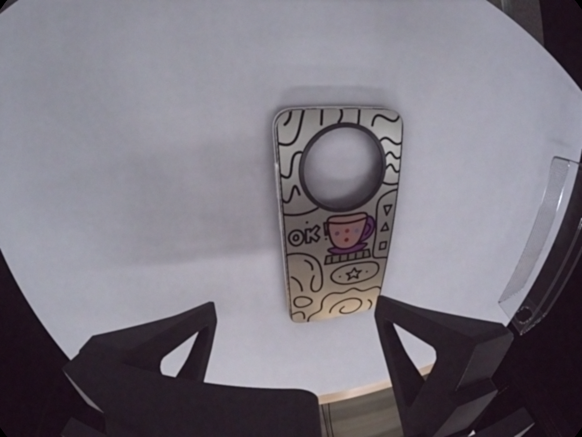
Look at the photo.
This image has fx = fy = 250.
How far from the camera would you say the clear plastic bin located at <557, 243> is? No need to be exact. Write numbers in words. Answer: Eighteen centimetres.
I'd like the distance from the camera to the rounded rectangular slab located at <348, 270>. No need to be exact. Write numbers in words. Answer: Eighteen centimetres.
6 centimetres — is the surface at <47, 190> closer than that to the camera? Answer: No.
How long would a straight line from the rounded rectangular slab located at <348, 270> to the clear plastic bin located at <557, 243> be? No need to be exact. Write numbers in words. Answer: Thirty centimetres.
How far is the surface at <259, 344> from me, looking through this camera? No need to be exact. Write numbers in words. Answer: Twenty-two centimetres.
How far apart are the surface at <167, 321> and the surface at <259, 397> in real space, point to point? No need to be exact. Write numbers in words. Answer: Six centimetres.
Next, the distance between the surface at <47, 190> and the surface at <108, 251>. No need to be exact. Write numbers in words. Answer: Seven centimetres.
